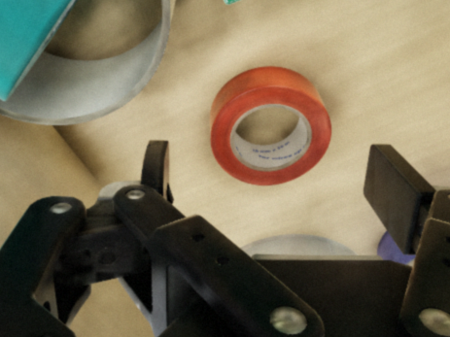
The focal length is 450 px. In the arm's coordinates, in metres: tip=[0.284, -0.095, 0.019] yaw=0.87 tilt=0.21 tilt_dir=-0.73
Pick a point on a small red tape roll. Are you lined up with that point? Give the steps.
Small red tape roll: pixel (279, 82)
Where the gripper would land: (255, 101)
Offset right in the image ~ 0.006 m
Offset up in the image ~ 0.019 m
Image right, in the arm's axes = (cos(yaw), sin(yaw)) = (cos(0.87), sin(0.87)) = (0.645, 0.764)
Image up, in the arm's axes = (-sin(yaw), cos(yaw)) = (-0.764, 0.645)
Move = offset right * image right + offset up * image up = 0.006 * (0.645, 0.764) + 0.019 * (-0.764, 0.645) = (-0.011, 0.017) m
Goal = tip + move = (0.284, -0.095) + (-0.011, 0.017) = (0.273, -0.078) m
Length of the move = sqrt((-0.011)**2 + 0.017**2) = 0.02025 m
Lined up (within 0.02 m)? 0.02025 >= 0.02, so no
